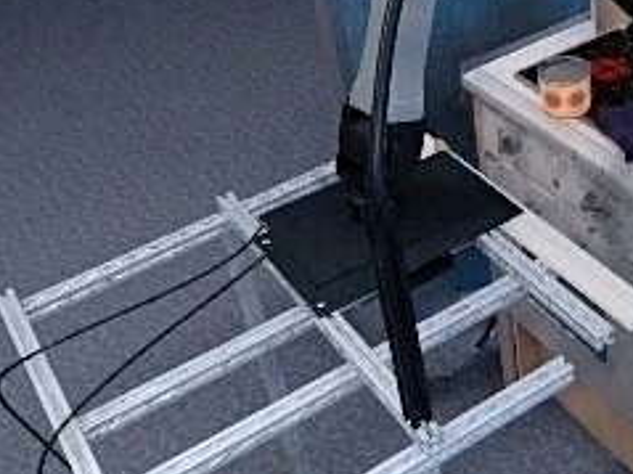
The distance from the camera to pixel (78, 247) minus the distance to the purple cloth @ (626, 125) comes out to 1.12 metres.
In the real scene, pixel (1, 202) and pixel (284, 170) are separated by 0.66 metres, point to point.
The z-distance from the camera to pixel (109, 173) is 2.50 metres.
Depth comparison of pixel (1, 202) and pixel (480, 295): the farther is pixel (1, 202).
